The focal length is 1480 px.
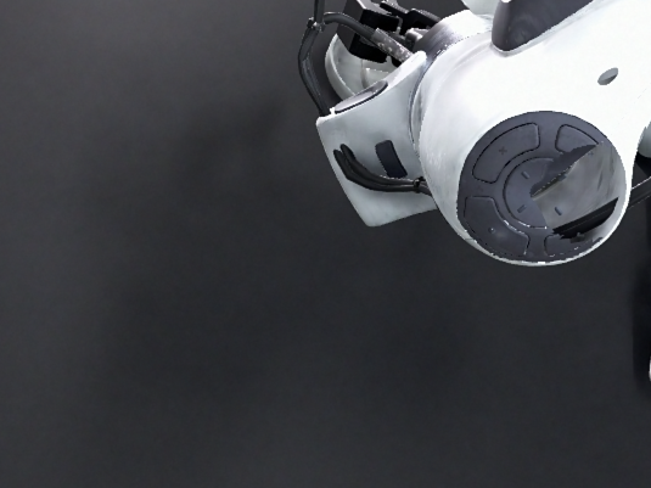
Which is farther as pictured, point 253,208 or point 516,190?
point 253,208

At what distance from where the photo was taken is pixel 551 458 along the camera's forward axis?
33.82 inches

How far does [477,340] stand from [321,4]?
0.251 m

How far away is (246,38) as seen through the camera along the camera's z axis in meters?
1.028

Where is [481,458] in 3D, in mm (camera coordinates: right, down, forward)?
(89, 122, 841)

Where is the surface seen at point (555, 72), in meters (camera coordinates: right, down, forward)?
(0.095, -0.071, 0.611)

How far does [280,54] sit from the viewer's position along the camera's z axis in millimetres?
1029

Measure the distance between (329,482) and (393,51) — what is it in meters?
0.231

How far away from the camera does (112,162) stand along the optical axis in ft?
2.957

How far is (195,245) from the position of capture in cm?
87.8

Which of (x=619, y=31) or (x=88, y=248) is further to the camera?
(x=88, y=248)

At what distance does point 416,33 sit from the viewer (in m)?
0.831

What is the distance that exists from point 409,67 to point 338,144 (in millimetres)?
53

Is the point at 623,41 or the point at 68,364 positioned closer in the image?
the point at 623,41

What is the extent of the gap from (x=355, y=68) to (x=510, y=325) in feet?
0.733

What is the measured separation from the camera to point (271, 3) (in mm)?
1065

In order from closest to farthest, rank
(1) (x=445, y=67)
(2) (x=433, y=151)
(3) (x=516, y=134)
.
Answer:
(3) (x=516, y=134) < (2) (x=433, y=151) < (1) (x=445, y=67)

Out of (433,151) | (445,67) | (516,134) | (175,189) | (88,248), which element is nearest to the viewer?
(516,134)

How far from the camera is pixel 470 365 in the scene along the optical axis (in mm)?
887

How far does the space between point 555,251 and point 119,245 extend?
1.052ft

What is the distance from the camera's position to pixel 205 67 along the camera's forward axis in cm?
99.1

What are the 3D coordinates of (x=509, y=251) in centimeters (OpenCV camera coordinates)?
(7.7, 0.3, 62.4)

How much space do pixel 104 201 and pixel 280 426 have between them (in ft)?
0.583
